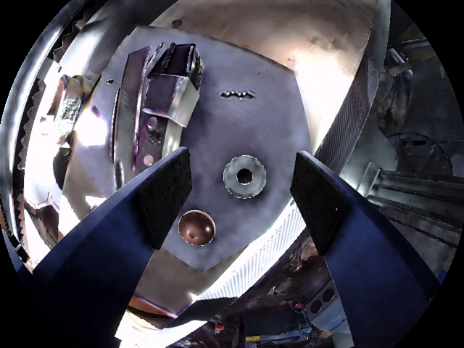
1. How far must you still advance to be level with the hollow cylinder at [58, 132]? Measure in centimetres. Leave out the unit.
1.1
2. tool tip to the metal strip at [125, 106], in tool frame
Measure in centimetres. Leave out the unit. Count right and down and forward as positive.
[-9.4, -4.4, 2.8]
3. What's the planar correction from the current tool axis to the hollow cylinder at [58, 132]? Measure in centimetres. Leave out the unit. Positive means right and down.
[-19.1, -3.7]
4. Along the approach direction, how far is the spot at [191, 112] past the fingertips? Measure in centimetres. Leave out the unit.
2.5
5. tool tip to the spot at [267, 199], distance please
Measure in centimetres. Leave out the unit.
3.0
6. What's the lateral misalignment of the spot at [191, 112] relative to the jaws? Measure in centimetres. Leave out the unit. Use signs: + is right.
-3.5
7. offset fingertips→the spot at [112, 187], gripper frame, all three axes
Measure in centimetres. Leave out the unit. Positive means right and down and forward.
[-11.0, 2.1, 0.9]
